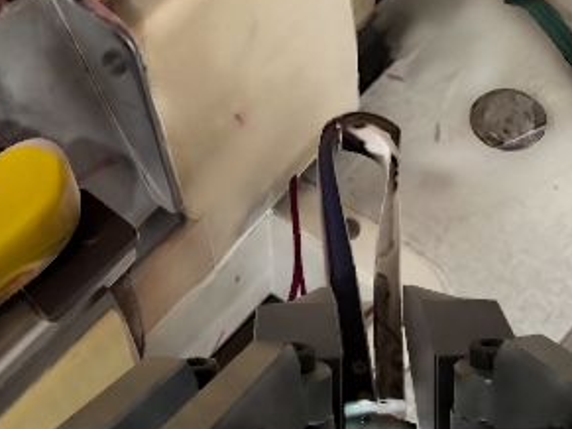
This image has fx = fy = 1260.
<question>Okay, the round coin like disc at (498, 111) versus the spot at pixel (124, 97): which one's closer to the camera?</question>
<answer>the spot at pixel (124, 97)</answer>
<question>How do the spot at pixel (179, 28) and the spot at pixel (262, 231) compare, which is closer to the camera?</question>
<answer>the spot at pixel (179, 28)</answer>
<question>Distance of the spot at pixel (517, 30) from the lens?</question>
<answer>around 15.2 inches</answer>
<question>depth from camera for the spot at pixel (219, 65)</question>
<answer>around 11.6 inches</answer>
<question>How far is the spot at pixel (179, 28) from the round coin like disc at (498, 111)?</question>
<answer>around 4.7 inches</answer>
<question>Find the depth of the spot at pixel (529, 18).</question>
<answer>around 15.3 inches</answer>
